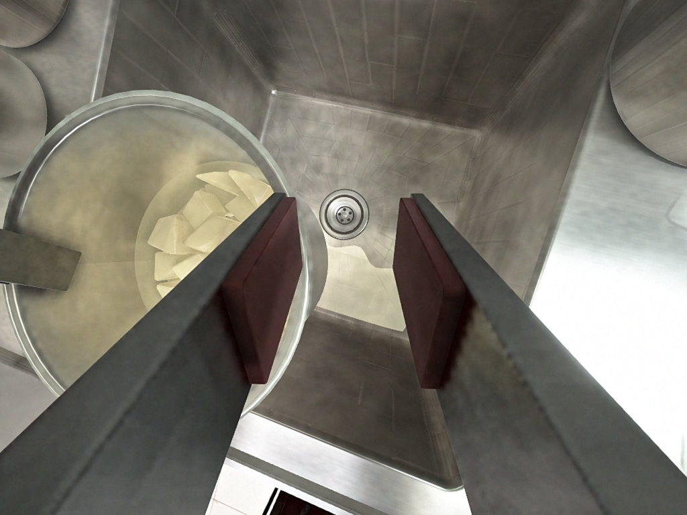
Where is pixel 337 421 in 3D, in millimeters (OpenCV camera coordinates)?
(-7, 190, 304)

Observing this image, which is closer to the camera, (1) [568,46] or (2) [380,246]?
(1) [568,46]

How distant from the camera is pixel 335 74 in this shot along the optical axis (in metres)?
0.510

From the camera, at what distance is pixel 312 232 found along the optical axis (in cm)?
17.3

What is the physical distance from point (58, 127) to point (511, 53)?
0.483 meters

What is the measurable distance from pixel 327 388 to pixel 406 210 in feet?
1.166

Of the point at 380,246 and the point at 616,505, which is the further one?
the point at 380,246

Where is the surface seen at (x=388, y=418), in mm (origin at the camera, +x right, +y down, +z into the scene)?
(57, 204, 333)

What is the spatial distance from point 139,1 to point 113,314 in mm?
391

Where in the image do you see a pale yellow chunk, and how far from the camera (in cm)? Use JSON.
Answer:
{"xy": [253, 192], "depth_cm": 18.7}

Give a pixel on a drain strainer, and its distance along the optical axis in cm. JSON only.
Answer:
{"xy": [340, 217], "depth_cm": 63.7}

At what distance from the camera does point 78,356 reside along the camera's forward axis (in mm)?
158

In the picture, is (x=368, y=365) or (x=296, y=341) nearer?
(x=296, y=341)

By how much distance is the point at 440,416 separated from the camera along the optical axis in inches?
13.85

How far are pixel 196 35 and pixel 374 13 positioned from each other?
27.6cm

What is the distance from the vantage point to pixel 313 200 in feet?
2.064

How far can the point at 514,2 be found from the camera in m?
0.292

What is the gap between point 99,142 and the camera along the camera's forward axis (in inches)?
5.82

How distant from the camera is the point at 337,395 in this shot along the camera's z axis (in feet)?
1.155
